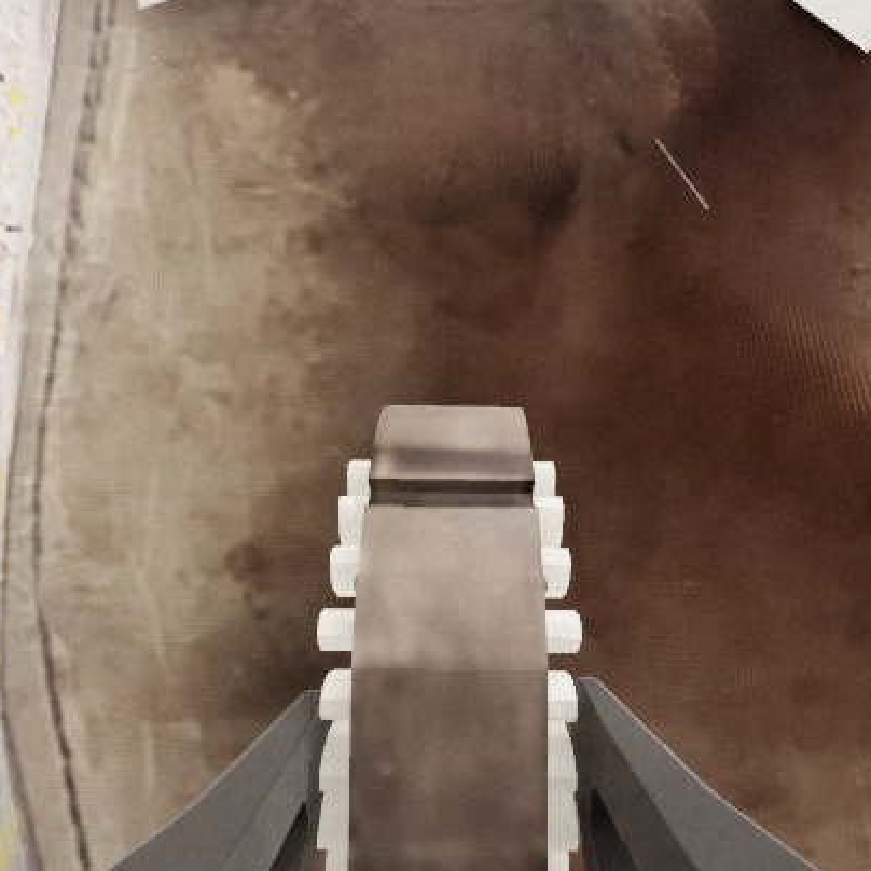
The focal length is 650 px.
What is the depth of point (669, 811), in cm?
6.4
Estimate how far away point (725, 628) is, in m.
0.19
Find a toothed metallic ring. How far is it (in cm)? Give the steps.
Position in the image: (471, 779)
Opposite edges: (323, 688), (575, 688)
Span in the image = 575 − 323 = 252 px
Physical span ≈ 3.7 cm
Depth = focal length × physical span ÷ span in the image = 650 × 3.7 ÷ 252 = 9.5 cm
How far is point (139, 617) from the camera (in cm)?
19.1
